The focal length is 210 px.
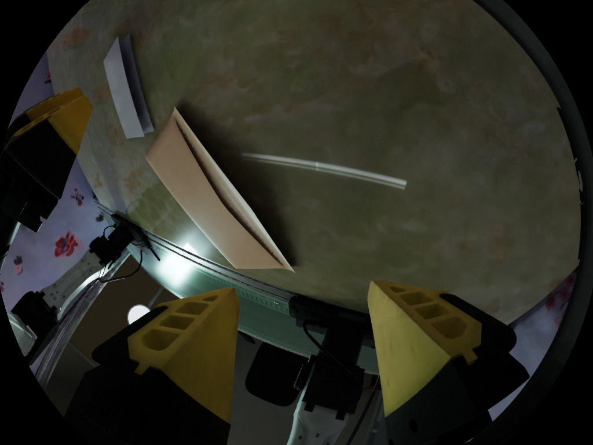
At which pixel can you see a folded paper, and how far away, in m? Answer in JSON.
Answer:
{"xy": [129, 116], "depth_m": 0.167}

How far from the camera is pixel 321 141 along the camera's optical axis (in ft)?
0.444

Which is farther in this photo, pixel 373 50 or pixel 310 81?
pixel 310 81

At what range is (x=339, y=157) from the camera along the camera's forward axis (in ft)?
0.455

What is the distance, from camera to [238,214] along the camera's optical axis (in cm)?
22.3

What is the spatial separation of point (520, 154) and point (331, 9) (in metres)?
0.148

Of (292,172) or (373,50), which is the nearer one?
(373,50)

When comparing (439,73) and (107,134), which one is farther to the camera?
(107,134)

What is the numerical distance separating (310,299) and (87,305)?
38.99 inches

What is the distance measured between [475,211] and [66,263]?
1.079 meters

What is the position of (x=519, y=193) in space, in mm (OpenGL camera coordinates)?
(164, 22, -90)

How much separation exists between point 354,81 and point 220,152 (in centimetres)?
12.7

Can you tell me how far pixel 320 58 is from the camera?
0.097 metres

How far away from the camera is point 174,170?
0.681 ft

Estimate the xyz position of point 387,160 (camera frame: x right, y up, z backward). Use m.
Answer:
(0.061, 0.041, -0.126)

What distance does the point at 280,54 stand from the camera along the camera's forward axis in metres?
0.101

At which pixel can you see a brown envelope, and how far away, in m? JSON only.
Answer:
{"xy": [248, 244], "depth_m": 0.248}

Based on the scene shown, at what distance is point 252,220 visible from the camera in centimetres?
21.3

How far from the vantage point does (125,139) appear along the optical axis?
0.213 metres
